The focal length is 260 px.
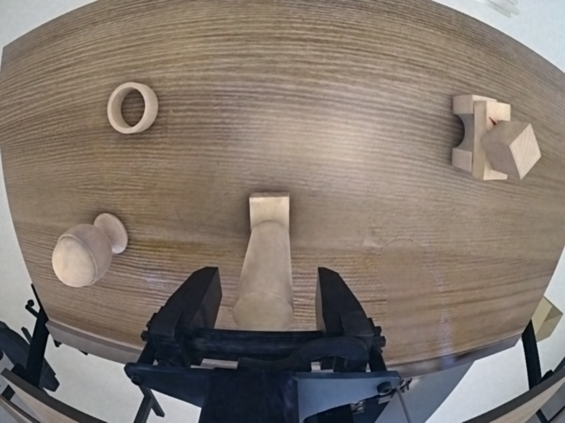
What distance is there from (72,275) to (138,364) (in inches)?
5.01

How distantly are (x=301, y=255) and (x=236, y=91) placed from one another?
14.5cm

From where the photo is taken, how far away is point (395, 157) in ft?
0.642

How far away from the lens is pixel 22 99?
16.7 cm

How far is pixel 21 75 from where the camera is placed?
6.21 inches

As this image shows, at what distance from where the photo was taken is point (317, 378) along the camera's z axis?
7.1 cm

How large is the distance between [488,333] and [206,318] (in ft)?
1.332

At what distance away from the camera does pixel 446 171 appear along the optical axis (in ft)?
0.652

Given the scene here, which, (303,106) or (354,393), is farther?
(303,106)

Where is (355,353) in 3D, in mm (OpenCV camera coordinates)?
(25, 49, 79)

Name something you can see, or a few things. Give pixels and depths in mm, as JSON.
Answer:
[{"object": "wooden egg cup", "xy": [106, 226], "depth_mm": 206}, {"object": "ring", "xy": [113, 98], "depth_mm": 164}, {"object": "wooden block", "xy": [467, 109], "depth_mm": 160}, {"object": "wooden cube", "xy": [520, 154], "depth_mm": 117}, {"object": "cylinder", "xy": [268, 284], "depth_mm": 119}]

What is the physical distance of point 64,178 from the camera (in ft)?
0.654

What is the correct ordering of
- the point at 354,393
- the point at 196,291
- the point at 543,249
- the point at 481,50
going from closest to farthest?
the point at 354,393 < the point at 196,291 < the point at 481,50 < the point at 543,249

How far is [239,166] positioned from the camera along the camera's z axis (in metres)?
0.199

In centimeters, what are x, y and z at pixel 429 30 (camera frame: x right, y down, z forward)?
(12.4, -15.2, 15.8)

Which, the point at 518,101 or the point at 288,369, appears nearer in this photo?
the point at 288,369

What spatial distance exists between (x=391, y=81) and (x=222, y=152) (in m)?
0.145

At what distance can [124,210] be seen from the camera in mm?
211
